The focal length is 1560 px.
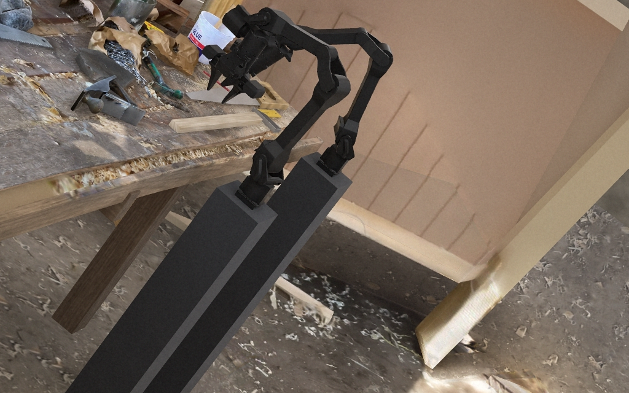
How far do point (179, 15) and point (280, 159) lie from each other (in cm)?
91.6

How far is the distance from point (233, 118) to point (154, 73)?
0.25 metres

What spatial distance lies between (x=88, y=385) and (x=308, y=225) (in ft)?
2.67

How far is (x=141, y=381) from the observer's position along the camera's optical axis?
4082mm

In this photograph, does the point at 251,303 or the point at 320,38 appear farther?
the point at 251,303

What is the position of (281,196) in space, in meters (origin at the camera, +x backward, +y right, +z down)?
(-4.508, -0.095, -0.001)

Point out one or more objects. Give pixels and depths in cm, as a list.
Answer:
- brown paper bag (180, 55): 444.1 cm
- grey bench plane (110, 90): 382.7 cm
- light wooden strip (235, 118): 432.3 cm
- crumpled brown paper (90, 19): 421.7 cm
- handsaw (29, 38): 388.4 cm

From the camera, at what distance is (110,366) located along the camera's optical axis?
160.13 inches

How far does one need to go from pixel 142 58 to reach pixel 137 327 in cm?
75.1

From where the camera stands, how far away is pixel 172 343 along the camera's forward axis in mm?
4064

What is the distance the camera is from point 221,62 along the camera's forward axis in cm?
389.1

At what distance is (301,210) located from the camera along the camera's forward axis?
4.49 metres

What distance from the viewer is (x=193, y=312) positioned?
4.00m

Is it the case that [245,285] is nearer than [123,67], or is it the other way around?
[123,67]

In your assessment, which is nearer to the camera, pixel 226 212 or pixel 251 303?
pixel 226 212

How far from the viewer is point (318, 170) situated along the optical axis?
14.667 feet

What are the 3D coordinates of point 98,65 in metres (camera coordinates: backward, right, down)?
(-3.981, -0.552, -0.335)

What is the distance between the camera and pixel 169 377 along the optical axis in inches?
185.64
